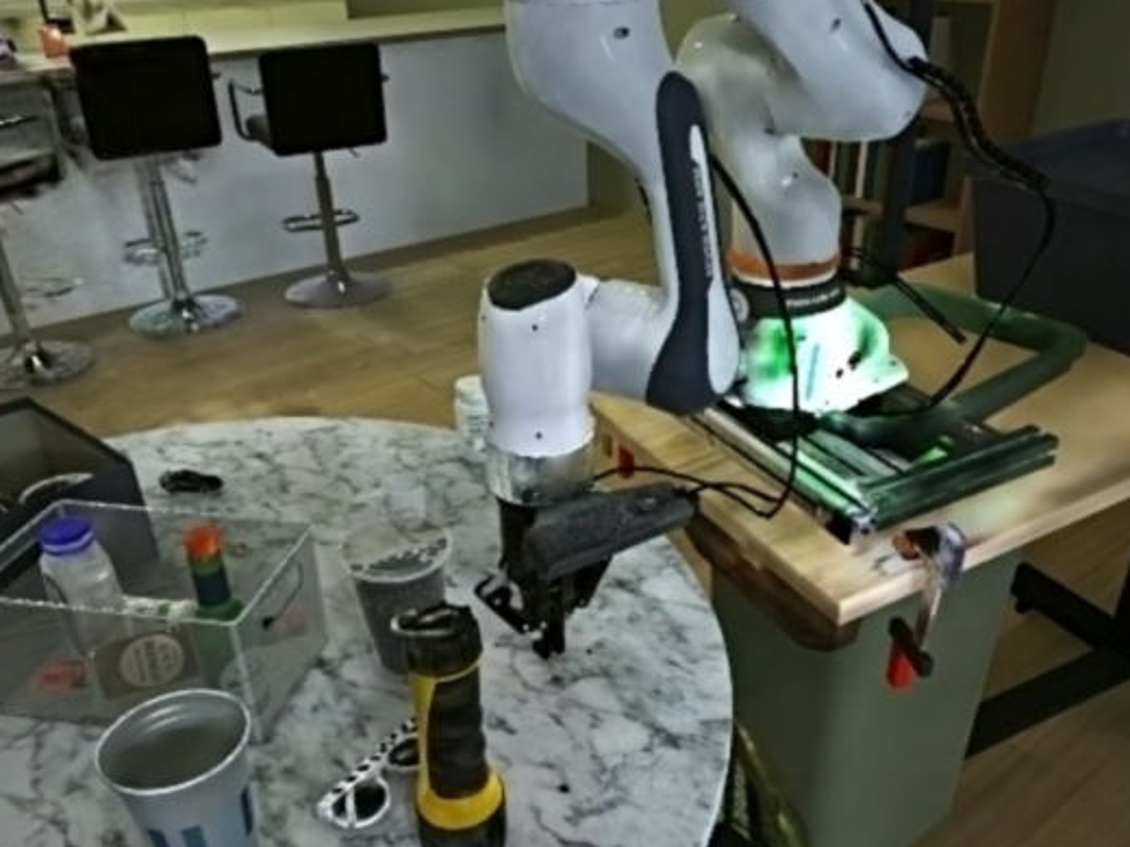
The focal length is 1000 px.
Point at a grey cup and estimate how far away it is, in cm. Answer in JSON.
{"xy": [172, 756], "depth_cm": 71.7}
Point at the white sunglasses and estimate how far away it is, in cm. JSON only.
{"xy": [355, 808], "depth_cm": 76.2}
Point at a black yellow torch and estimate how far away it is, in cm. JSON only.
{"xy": [450, 795], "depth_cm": 69.1}
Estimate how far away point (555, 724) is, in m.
0.846
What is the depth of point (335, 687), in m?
0.891
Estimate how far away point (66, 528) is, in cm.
85.3
